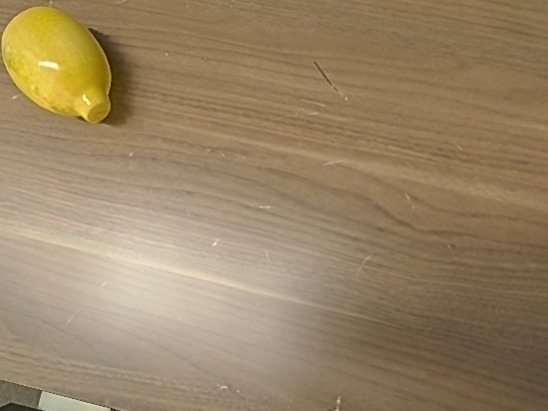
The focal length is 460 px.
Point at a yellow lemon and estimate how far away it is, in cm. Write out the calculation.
Pixel: (65, 70)
Edges: (29, 97), (92, 34)
Apparent size = √((92 − 29)² + (97 − 34)²) = 89 px
Physical size ≈ 6.0 cm
Distance = focal length × physical size / apparent size = 460 × 6.0 / 89 = 31.0 cm
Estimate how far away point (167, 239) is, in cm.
34.5
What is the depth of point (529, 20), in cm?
33.8
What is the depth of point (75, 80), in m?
0.303
